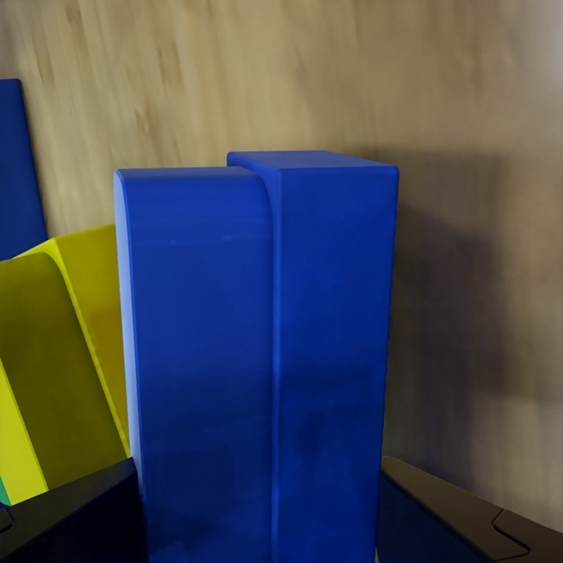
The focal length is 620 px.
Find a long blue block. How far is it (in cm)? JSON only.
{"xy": [256, 257], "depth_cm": 9.0}
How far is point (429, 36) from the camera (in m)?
0.12
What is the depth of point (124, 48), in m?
0.18
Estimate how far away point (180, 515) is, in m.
0.10
